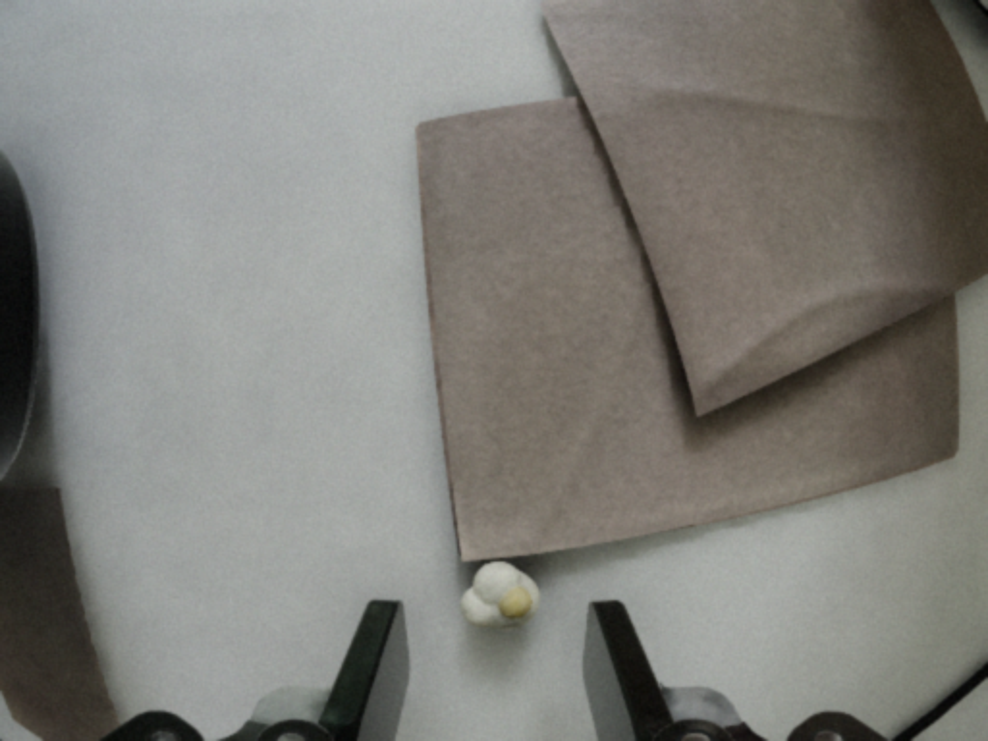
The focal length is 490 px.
Lining my fingers up with the point at <166, 12> takes a sideways move of 10cm left.
The hand is nearer to either the black power cord near <917, 724> or the brown napkin near <576, 423>, and that one is the brown napkin.
The left/right displacement of the point at <141, 357> relative to the tool tip is 10cm left.
Reaching the point at <369, 340> means the fingers travel 3cm left, 6cm up and 2cm forward.
The gripper's remaining advance to be level with the point at <141, 357> is 2cm.
